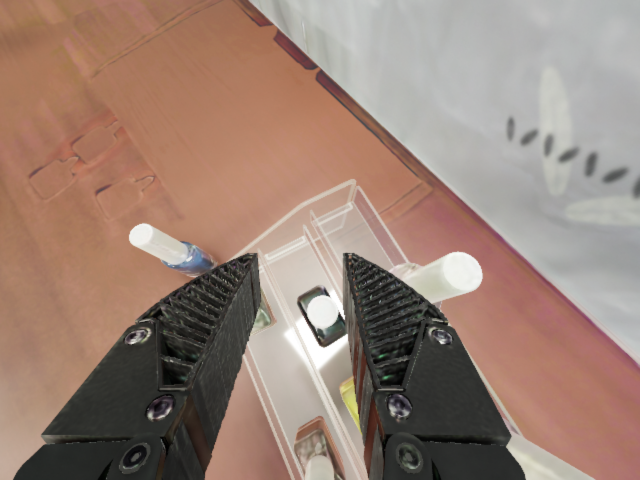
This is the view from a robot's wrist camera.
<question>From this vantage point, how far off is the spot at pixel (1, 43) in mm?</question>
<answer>335</answer>
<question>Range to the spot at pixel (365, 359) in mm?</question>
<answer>65</answer>
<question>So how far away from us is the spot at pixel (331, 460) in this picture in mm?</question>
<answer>157</answer>
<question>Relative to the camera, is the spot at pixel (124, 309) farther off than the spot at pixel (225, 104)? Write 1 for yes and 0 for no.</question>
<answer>0</answer>
